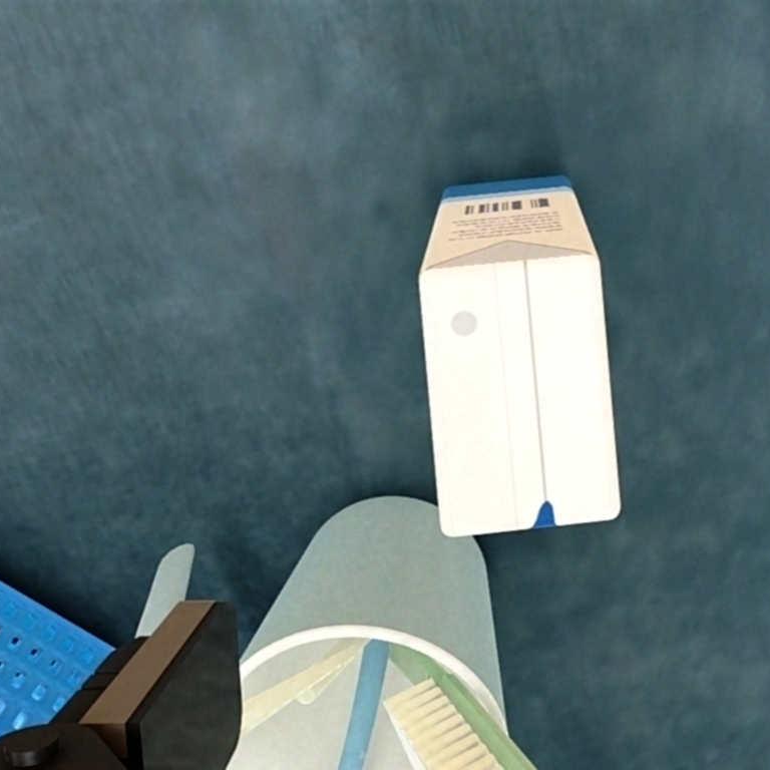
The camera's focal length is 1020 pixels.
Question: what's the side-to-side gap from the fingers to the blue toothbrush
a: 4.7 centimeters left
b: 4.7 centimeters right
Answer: a

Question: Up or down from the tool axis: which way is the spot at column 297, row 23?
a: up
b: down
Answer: a

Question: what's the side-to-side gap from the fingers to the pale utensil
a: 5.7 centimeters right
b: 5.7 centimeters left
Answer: b

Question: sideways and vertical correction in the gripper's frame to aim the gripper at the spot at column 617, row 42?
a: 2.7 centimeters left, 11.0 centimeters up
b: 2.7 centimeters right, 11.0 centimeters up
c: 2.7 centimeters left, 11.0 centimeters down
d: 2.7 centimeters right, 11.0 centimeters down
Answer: b

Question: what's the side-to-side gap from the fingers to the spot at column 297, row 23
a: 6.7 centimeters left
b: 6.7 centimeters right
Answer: a

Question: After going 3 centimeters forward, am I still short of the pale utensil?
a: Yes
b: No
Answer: a

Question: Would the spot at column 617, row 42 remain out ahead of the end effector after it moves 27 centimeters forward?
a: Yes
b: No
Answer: b

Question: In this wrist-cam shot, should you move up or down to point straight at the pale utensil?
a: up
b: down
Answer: b

